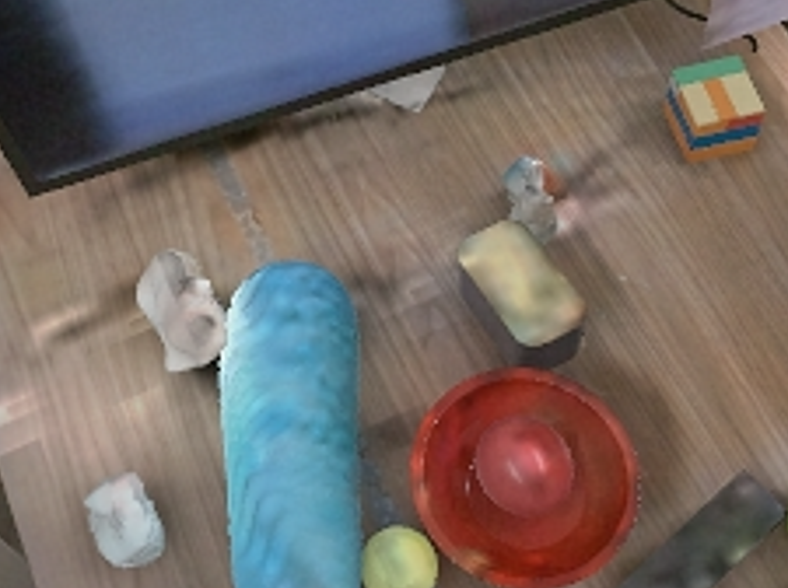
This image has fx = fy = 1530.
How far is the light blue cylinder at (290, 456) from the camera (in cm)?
111.3
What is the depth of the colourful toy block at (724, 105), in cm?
119.7
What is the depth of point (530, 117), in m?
1.28
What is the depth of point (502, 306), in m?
1.13
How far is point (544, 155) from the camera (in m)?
1.26
